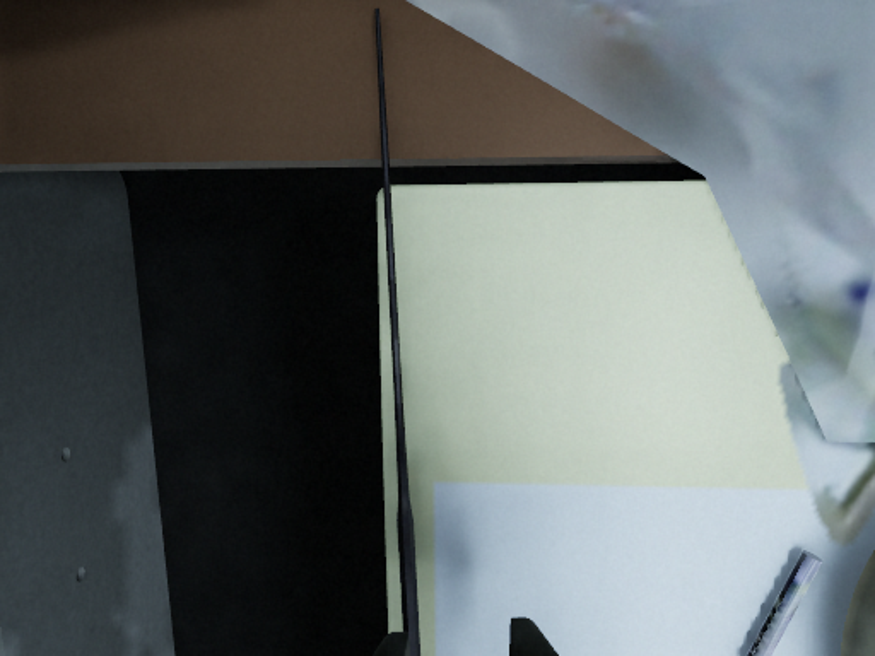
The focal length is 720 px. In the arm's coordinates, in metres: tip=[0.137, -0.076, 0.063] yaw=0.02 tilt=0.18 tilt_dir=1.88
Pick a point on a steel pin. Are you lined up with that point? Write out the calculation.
Steel pin: at (766, 648)
Where the gripper would land: (464, 597)
Offset right in the picture ≈ 0.050 m
Offset up in the picture ≈ -0.005 m
Picture right, in the arm's axes = (cos(yaw), sin(yaw)) = (cos(0.02), sin(0.02)) = (1.000, 0.020)
Picture up, in the arm's axes = (-sin(yaw), cos(yaw)) = (-0.020, 1.000)
Move = offset right × picture right + offset up × picture up = 0.050 × (1.000, 0.020) + (-0.005) × (-0.020, 1.000) = (0.050, -0.004) m
Target = tip + move = (0.137, -0.076) + (0.050, -0.004) = (0.187, -0.080) m
Length of the move = √(0.050² + (-0.004)²) = 0.050 m
Lined up (within 0.02 m)? 0.050 ≥ 0.02, so no
